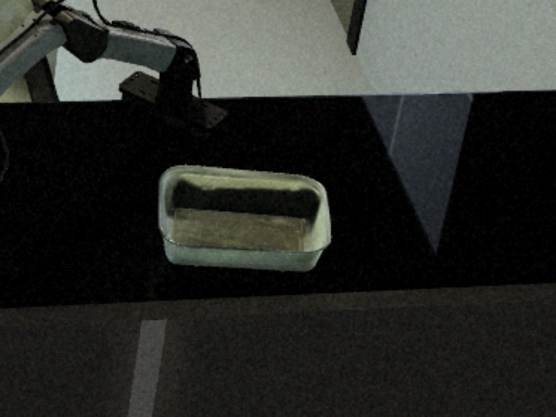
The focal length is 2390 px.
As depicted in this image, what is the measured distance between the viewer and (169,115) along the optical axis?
14.023 feet

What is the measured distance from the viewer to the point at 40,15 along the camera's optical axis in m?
3.913

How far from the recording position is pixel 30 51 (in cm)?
390.8

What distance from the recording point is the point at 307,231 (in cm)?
407.0

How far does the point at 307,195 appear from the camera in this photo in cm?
409.0

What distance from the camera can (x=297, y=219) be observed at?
13.432ft

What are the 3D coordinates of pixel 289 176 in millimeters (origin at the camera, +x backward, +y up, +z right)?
(-4081, 55, 20)

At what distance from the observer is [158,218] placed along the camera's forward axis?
3.934 metres

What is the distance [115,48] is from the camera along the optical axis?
4.056m

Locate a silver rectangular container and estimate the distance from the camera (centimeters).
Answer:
(285, 207), 409.6 centimeters

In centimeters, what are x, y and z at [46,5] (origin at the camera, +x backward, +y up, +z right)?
(-396.5, 33.9, -38.5)
